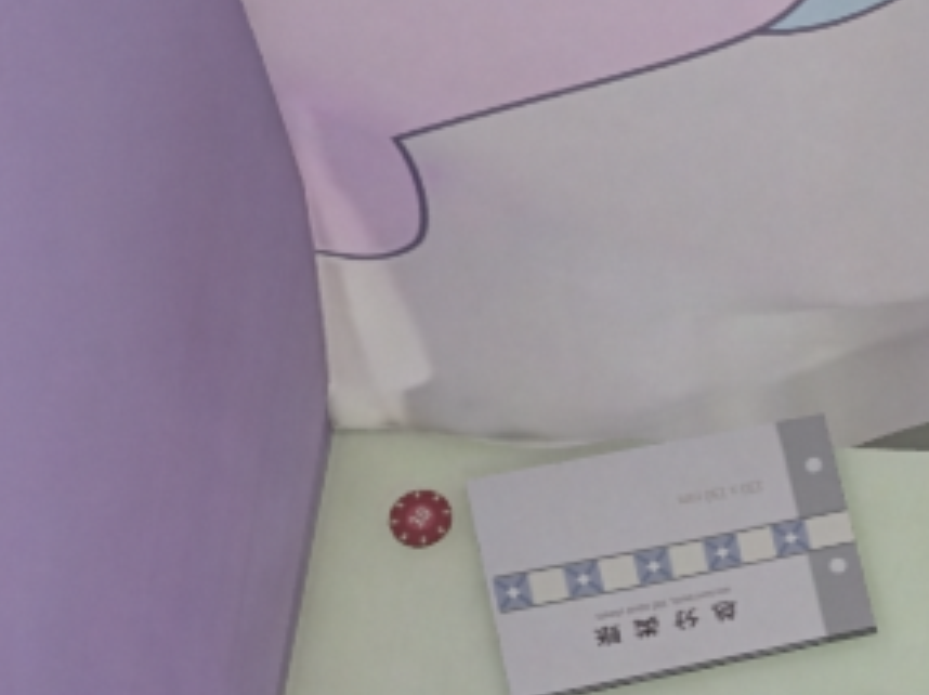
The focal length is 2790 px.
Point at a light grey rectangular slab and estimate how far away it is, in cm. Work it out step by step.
Pixel: (628, 521)
Opposite edges: (490, 594), (850, 520)
Size in pixels = √((850 − 490)² + (594 − 520)²) = 368 px
Physical size ≈ 22.3 cm
Depth = focal length × physical size ÷ size in pixels = 2790 × 22.3 ÷ 368 = 169.1 cm
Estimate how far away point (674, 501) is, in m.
1.709
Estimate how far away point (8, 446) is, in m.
1.066
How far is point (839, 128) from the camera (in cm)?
145.3
